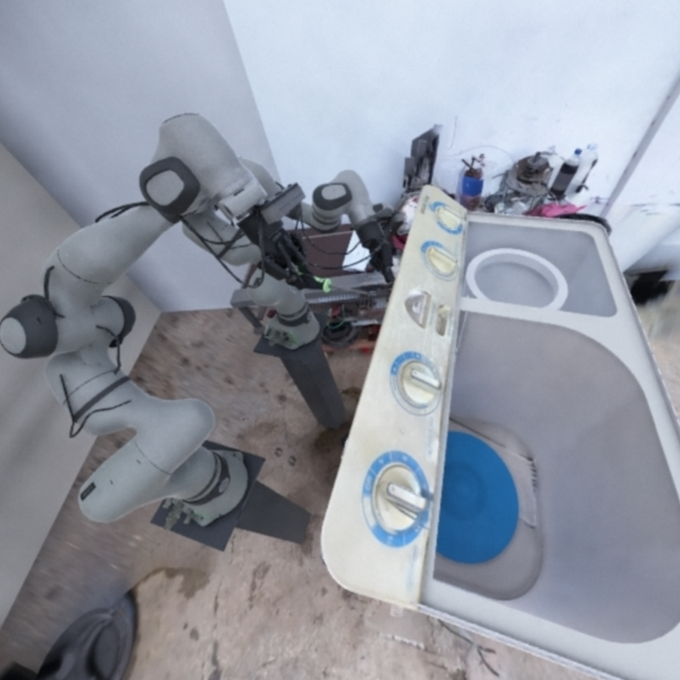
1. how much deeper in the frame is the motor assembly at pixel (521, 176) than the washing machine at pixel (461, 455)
approx. 478 millimeters
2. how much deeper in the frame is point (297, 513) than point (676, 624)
approx. 1337 millimeters
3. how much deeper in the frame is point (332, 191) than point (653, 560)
approx. 427 millimeters
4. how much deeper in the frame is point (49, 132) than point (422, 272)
approx. 1035 millimeters
